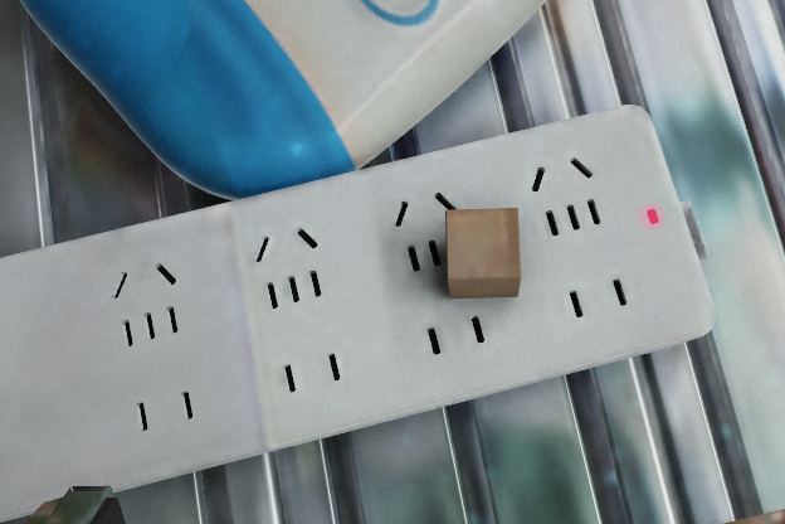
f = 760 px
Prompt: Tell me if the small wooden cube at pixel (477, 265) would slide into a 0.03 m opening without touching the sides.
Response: yes

